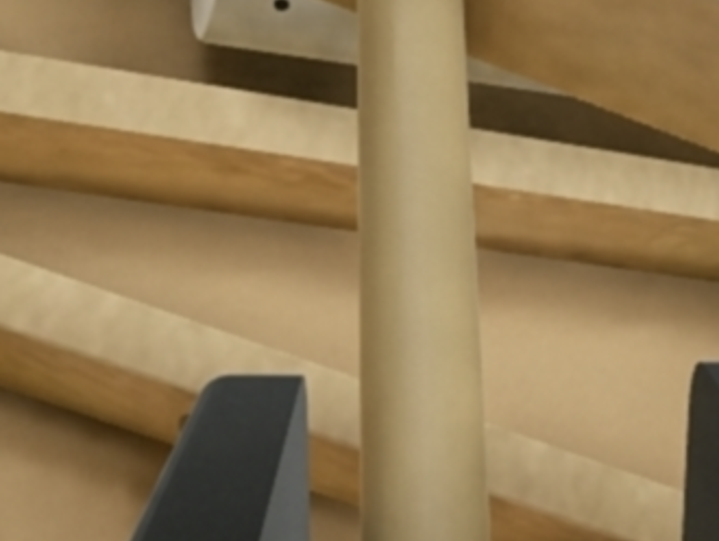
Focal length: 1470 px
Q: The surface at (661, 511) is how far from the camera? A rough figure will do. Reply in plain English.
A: The scene depth at the surface at (661, 511) is 20 cm.
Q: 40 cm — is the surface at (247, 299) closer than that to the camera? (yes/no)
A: Yes
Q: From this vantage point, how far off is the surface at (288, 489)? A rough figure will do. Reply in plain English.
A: From the lens, the surface at (288, 489) is about 8 cm away.
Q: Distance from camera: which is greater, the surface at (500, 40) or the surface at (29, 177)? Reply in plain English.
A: Of the surface at (500, 40) and the surface at (29, 177), the camera is farther from the surface at (29, 177).
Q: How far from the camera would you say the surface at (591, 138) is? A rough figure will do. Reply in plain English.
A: The depth of the surface at (591, 138) is 26 cm.
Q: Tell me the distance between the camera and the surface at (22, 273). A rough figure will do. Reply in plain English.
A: From the viewpoint of this photo, the surface at (22, 273) is 19 cm away.
